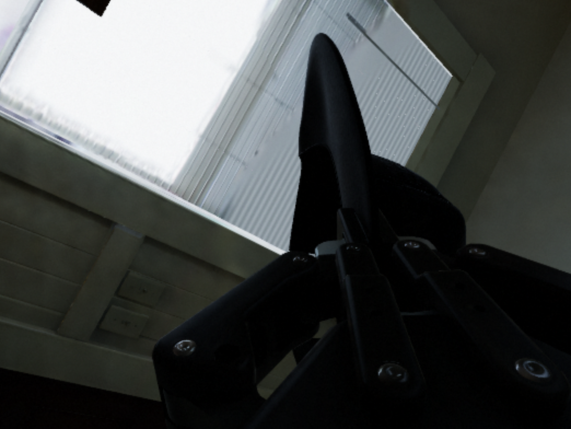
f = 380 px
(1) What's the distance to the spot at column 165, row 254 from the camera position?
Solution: 1057 millimeters
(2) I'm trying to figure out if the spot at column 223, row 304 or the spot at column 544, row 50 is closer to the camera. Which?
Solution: the spot at column 223, row 304
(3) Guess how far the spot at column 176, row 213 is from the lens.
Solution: 1031 millimeters
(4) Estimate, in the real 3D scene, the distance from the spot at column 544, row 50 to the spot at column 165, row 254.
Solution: 1765 millimeters
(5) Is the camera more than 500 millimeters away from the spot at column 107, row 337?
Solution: yes
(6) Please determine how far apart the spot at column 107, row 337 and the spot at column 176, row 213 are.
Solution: 392 millimeters
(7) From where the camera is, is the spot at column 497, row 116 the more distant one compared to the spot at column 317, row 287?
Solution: yes
